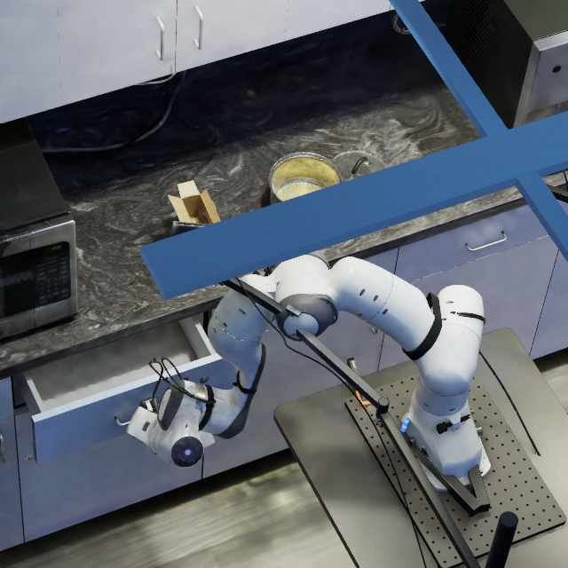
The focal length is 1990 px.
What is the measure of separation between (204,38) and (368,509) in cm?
106.4

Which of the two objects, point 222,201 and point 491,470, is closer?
point 491,470

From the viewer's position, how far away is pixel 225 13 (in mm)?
4242

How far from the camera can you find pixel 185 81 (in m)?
4.84

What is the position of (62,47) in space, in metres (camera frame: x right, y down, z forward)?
(-0.456, -0.487, 4.101)

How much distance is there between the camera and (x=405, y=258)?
476.2 cm

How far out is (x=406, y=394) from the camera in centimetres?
436.9

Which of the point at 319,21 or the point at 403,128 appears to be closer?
the point at 319,21

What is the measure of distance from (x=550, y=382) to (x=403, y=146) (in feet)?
3.31

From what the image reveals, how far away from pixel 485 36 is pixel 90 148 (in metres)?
0.98

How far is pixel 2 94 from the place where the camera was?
4.13 metres

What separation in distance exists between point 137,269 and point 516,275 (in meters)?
1.05

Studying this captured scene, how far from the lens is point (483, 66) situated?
4787 millimetres

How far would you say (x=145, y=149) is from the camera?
15.686 ft

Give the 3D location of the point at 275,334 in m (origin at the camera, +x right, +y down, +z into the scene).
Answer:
(-0.020, 0.120, 4.764)

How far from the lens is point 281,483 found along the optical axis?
5255 millimetres

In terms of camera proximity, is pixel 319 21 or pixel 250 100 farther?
pixel 250 100
